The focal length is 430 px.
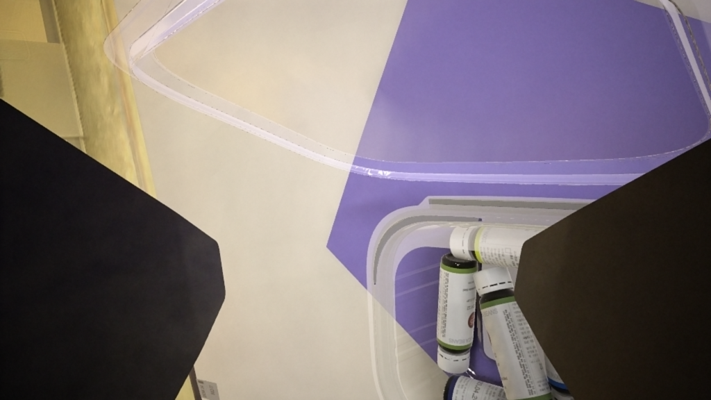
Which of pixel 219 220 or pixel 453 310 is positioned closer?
pixel 453 310

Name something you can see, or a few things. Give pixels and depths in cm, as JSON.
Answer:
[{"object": "green banded bottle", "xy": [454, 307], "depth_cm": 27.4}]

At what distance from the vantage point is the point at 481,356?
294mm

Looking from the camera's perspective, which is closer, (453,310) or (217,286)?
(217,286)

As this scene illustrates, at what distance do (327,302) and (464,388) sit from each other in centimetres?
18.1

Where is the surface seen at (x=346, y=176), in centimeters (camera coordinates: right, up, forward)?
(-0.8, 2.1, 37.5)

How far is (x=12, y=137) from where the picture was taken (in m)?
0.031

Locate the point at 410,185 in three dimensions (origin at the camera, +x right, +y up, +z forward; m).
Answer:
(0.041, 0.011, 0.321)

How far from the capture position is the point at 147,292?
0.165ft

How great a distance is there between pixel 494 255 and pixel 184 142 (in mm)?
518

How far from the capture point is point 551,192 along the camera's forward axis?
24.4 cm

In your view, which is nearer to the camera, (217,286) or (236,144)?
(217,286)

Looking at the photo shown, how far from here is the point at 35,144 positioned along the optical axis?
0.034 m

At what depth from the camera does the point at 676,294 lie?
40 millimetres

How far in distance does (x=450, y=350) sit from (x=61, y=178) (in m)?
0.279

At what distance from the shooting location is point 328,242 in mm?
404

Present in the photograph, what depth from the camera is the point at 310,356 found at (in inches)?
17.88

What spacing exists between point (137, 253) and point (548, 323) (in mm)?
58
